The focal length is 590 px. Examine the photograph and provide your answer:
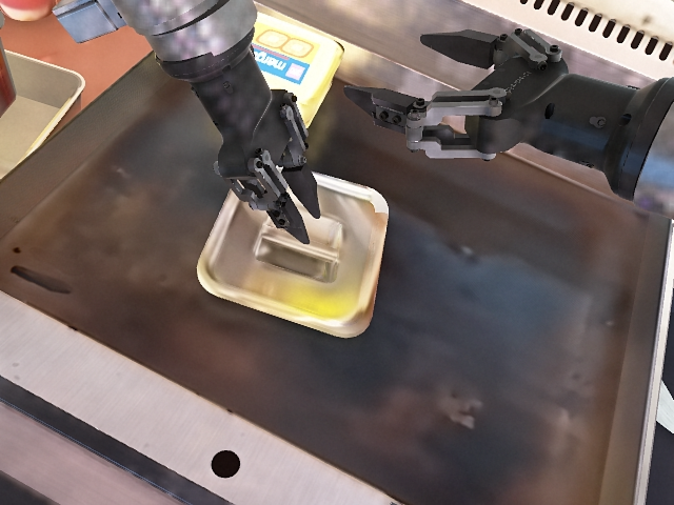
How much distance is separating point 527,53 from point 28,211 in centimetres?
44.3

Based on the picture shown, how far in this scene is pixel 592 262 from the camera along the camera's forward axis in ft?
2.017

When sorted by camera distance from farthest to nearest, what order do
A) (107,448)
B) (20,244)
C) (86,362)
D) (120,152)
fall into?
(120,152), (20,244), (86,362), (107,448)

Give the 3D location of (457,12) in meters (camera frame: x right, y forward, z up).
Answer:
(0.128, 0.632, 0.256)

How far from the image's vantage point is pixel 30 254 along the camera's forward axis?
1.699ft

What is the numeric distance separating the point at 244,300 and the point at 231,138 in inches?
5.67

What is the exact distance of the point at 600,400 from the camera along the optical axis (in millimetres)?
526

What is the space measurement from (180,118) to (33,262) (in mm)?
218

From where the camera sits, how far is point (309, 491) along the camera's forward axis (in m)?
0.444

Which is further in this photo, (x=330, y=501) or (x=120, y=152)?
(x=120, y=152)

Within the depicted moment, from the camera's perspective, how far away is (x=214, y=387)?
1.565ft

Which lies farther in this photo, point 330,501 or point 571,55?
point 571,55

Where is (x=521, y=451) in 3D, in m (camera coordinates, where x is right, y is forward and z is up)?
(0.152, 0.488, -0.164)

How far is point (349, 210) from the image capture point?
1.904ft

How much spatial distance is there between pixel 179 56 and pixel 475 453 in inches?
14.64

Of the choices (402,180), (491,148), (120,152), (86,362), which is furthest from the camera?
(402,180)

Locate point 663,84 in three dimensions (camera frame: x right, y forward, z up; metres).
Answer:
(0.172, 0.312, 0.088)

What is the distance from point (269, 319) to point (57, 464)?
7.63 inches

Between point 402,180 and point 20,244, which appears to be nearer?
point 20,244

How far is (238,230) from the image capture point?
54.6cm

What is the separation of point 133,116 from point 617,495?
22.34 inches

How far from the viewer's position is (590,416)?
51.6 cm

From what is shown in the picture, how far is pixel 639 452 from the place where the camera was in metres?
0.448
